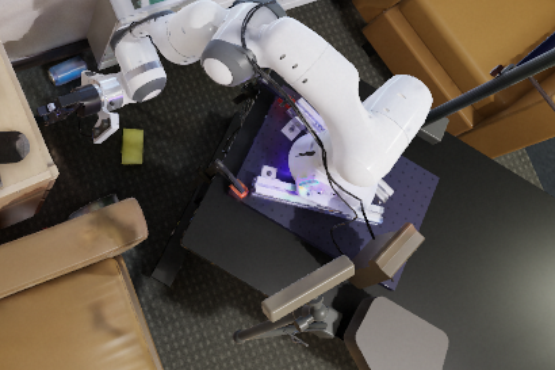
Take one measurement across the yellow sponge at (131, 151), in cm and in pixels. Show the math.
Real size ≈ 11.9 cm
Opposite edges: (131, 165), (133, 128)
Size in the image = sqrt((133 - 131)^2 + (165 - 128)^2) = 37 px
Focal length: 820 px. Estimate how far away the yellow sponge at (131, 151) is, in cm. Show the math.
Depth = focal length * real size / size in the image = 820 * 11.9 / 37 = 263.7 cm
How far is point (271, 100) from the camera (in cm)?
202.2
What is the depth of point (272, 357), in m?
2.582
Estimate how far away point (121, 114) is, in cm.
270.6
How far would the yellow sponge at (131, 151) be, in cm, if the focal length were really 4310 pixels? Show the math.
Depth = focal length * real size / size in the image = 4310 * 11.9 / 37 = 1386.2 cm
